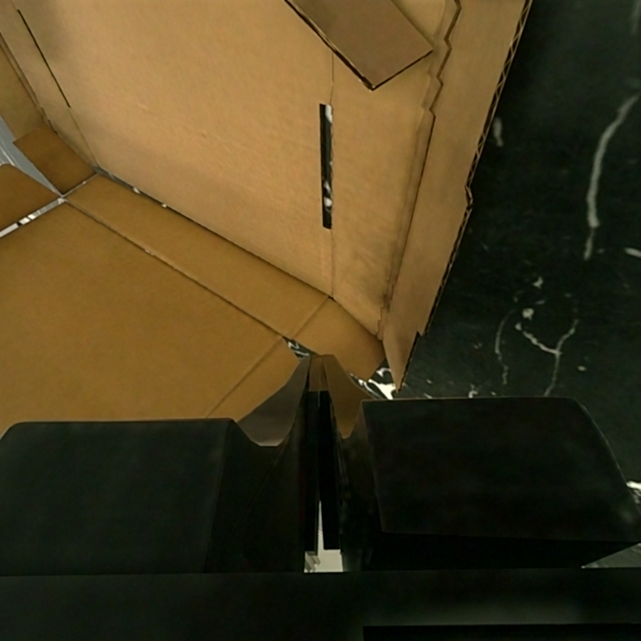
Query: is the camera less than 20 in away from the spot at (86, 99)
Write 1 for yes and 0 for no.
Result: 1
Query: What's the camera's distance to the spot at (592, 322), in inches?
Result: The spot at (592, 322) sits about 4.7 in away.
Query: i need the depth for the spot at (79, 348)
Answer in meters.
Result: Around 0.186 m.
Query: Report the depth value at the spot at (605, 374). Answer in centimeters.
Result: It's about 12.9 cm away.
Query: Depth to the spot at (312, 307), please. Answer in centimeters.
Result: Its depth is about 19.1 cm.
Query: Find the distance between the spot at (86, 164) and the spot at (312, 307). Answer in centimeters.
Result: I'd say 20.1 cm.
